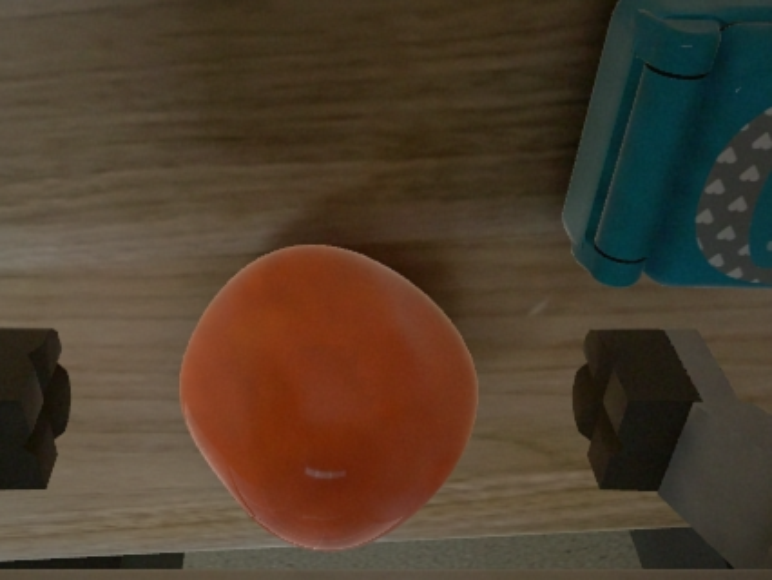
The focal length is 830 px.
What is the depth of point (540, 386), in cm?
20.7
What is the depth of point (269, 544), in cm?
24.7
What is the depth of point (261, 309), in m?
0.150
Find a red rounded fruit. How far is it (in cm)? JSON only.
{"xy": [319, 352], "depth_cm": 14.2}
